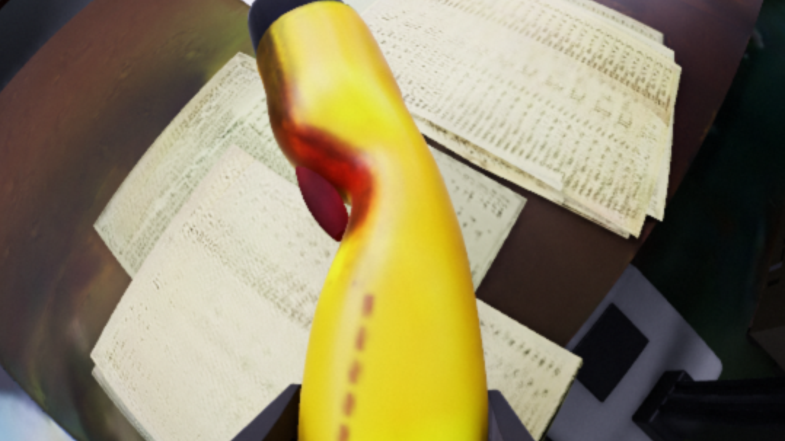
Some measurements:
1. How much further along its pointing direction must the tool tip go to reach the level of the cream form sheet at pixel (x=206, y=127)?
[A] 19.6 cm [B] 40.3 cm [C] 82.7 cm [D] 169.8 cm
[A] 19.6 cm
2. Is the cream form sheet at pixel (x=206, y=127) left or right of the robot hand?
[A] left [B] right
[A] left
